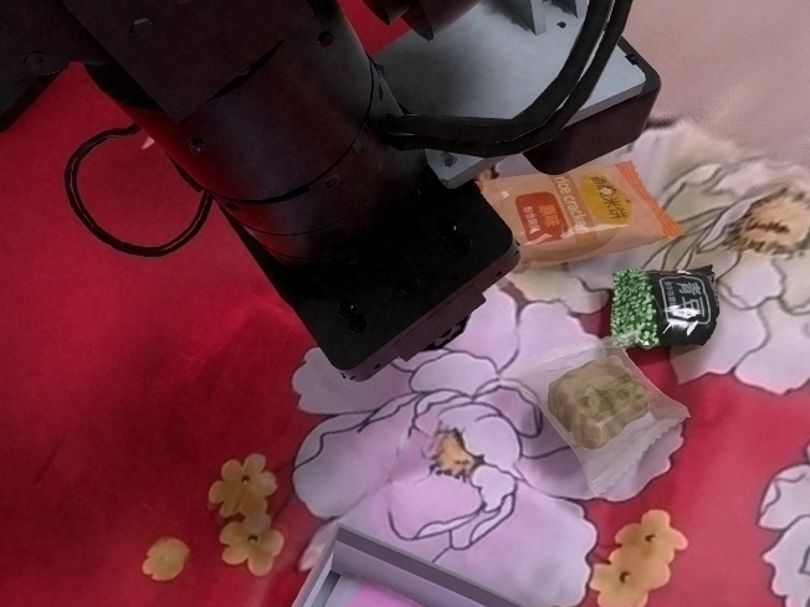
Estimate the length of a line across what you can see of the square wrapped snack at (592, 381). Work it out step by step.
Physical size ≈ 5.7 cm
Edge pixels: (563, 346), (647, 447)
Size in the image = √((647 - 563)² + (447 - 346)²) = 131 px
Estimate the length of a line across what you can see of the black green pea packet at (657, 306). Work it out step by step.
Physical size ≈ 4.6 cm
Edge pixels: (611, 309), (719, 304)
Size in the image = √((719 - 611)² + (309 - 304)²) = 108 px
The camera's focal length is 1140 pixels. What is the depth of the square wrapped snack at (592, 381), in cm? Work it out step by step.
Distance from the camera = focal length × physical size / size in the image = 1140 × 5.7 / 131 = 49.6 cm
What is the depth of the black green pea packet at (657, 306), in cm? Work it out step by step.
Distance from the camera = focal length × physical size / size in the image = 1140 × 4.6 / 108 = 48.6 cm
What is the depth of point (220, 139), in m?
0.26
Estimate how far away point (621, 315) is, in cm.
51.0
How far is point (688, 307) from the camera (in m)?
0.50
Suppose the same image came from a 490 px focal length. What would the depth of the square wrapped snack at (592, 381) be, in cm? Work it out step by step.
Distance from the camera = focal length × physical size / size in the image = 490 × 5.7 / 131 = 21.3 cm
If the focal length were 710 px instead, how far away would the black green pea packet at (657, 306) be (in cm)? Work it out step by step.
Distance from the camera = focal length × physical size / size in the image = 710 × 4.6 / 108 = 30.2 cm
